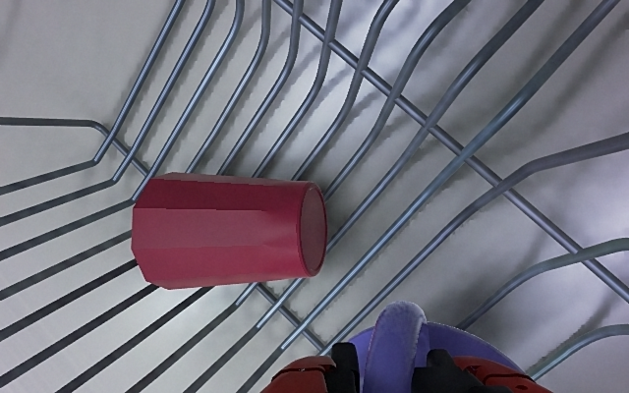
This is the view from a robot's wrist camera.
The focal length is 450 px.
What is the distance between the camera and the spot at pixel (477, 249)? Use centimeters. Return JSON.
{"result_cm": 14.8}

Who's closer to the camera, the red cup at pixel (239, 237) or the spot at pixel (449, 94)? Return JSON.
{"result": "spot at pixel (449, 94)"}

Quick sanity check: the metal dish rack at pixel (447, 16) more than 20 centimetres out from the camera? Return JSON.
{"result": false}

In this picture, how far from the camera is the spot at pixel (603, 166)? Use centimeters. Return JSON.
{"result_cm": 12.9}

